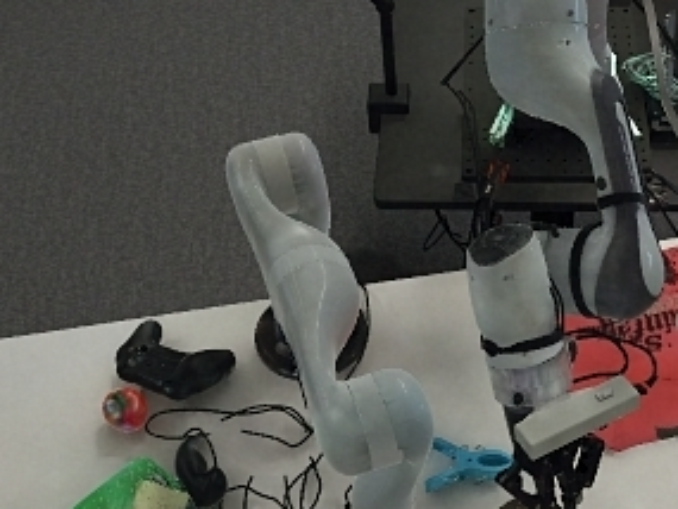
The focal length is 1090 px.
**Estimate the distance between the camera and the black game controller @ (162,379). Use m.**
1.49 metres.

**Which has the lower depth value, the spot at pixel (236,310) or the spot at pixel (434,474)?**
The spot at pixel (434,474).

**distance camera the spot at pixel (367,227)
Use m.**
2.76 metres.

